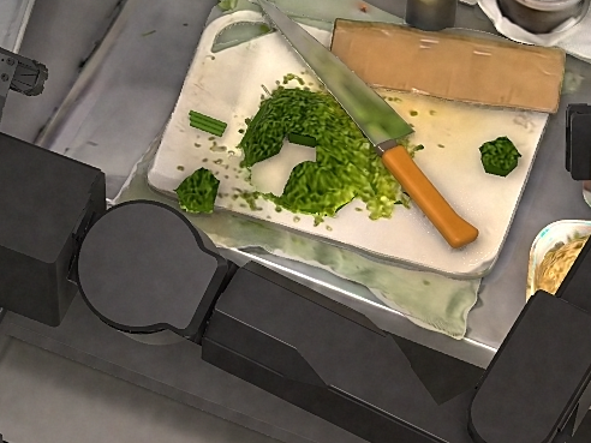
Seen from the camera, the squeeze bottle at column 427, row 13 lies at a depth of 4.4 metres.
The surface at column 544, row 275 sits 4.2 metres from the camera.
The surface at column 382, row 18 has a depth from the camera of 4.5 metres.
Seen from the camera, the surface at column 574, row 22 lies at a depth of 4.4 metres.
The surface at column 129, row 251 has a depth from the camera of 3.9 metres.
